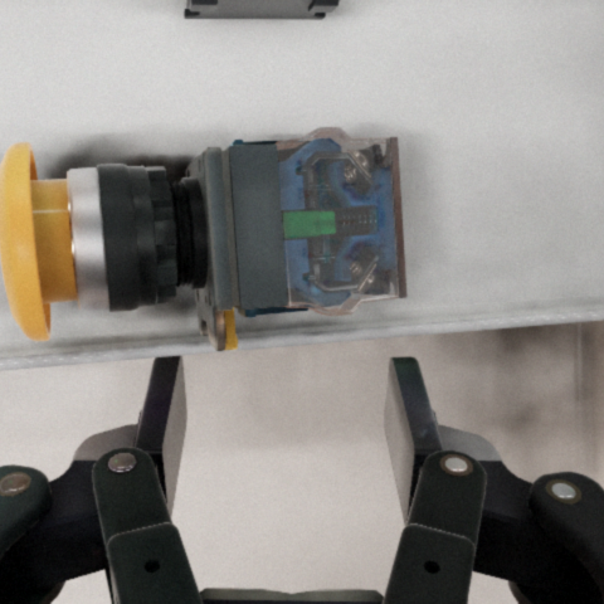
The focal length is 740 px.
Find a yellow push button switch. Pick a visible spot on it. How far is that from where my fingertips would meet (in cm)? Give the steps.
Where the fingertips would meet: at (280, 377), depth ≈ 18.8 cm
Yellow push button switch: at (101, 248), depth ≈ 13.6 cm
Ahead = object depth - fingertip depth = 13.6 - 18.8 = -5.2 cm
Right of the fingertips ≈ -3.4 cm
Down from the fingertips ≈ -2.9 cm
Straight-line distance = √(ahead² + right² + down²) = √((-5.2)² + (-3.4)² + (-2.9)²) = 6.9 cm
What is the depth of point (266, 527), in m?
0.251
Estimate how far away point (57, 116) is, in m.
0.166
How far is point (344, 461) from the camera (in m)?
0.253
